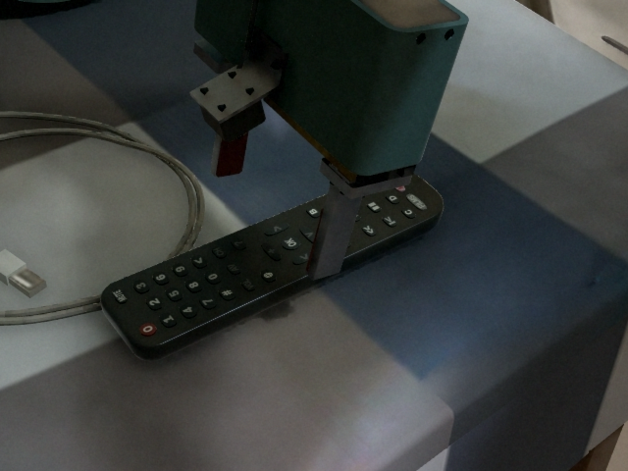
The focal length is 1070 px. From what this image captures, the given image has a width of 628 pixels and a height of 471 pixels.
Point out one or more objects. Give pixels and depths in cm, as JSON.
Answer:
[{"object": "white charging cable", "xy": [5, 268], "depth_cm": 59.4}]

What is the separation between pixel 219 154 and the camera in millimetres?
598

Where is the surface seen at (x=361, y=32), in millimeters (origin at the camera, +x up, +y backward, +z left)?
(85, -453, -20)

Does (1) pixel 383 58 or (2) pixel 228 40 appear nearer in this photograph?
(1) pixel 383 58

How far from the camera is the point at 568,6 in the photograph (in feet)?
3.67

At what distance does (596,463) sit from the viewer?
35.75 inches

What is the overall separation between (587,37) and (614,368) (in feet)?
1.69

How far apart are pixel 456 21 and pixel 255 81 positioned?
10.4 cm

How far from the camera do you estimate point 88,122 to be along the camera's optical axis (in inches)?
27.69

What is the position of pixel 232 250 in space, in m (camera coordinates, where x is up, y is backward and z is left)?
(-0.008, -0.598, 0.046)

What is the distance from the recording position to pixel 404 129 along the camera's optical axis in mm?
478

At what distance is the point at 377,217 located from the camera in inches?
24.59

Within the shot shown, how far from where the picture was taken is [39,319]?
573mm

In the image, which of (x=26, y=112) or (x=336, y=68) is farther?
(x=26, y=112)

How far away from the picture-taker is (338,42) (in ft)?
1.53

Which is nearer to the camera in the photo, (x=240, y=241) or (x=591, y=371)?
(x=240, y=241)

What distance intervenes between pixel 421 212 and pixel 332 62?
0.18 metres
